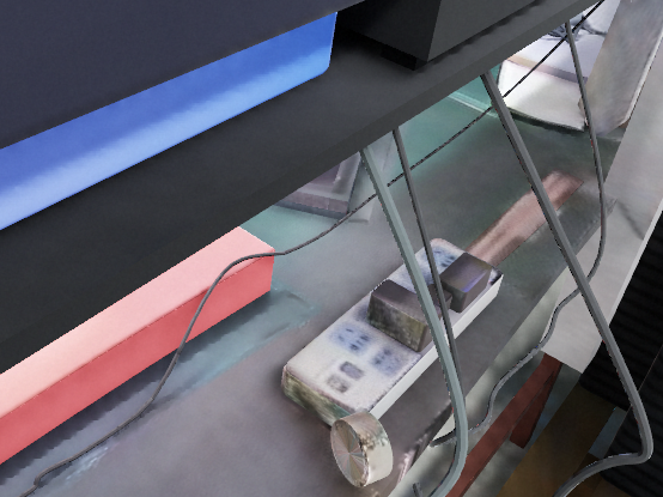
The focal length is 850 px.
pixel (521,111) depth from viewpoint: 1281 mm
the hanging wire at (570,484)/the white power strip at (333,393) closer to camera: The hanging wire
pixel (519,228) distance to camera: 1050 mm
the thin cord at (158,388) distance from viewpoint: 749 mm
